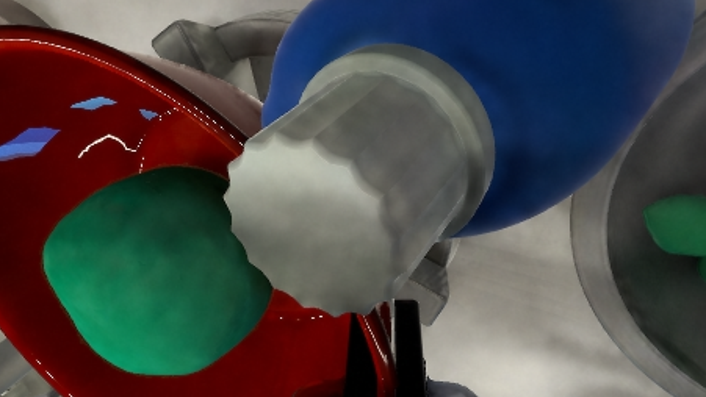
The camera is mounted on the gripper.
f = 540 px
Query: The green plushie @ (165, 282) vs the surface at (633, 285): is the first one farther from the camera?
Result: No
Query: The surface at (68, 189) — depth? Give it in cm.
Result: It's roughly 19.7 centimeters from the lens.
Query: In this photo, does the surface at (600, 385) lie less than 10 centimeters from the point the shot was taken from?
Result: No
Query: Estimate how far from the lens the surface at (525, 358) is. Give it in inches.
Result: That's 8.4 inches.
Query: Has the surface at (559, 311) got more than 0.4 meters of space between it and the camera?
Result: No
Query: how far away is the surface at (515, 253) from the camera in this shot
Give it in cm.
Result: Approximately 19.1 centimeters.
